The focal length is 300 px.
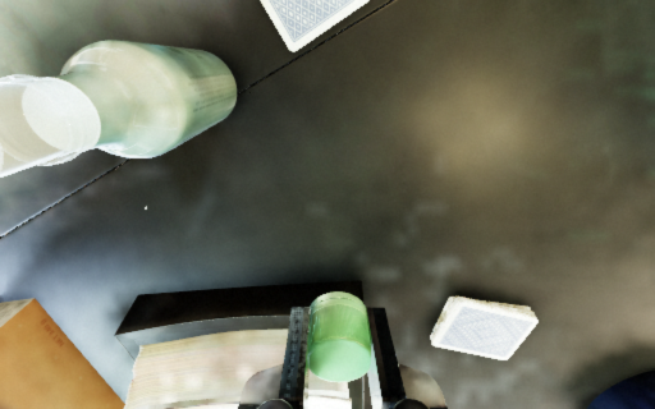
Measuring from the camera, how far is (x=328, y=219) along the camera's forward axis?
0.855ft

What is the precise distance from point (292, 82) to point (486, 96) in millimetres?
144

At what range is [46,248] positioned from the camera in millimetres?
266

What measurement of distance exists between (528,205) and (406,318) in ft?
0.529

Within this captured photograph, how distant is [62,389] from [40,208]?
0.607ft

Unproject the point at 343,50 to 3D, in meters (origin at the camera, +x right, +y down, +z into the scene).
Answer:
(0.011, -0.106, 0.205)

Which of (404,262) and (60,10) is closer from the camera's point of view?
(60,10)

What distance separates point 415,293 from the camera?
0.299 meters

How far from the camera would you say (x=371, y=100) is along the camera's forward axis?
0.220 m

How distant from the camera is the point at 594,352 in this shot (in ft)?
1.126

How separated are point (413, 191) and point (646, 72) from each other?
184 mm

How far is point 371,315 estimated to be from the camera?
0.376 ft

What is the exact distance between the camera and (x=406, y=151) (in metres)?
0.237

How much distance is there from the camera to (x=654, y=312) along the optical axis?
31.9 cm

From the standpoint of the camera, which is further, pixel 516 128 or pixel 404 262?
pixel 404 262

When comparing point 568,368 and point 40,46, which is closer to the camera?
point 40,46

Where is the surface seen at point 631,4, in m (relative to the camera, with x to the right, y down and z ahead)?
(0.202, -0.133, 0.198)
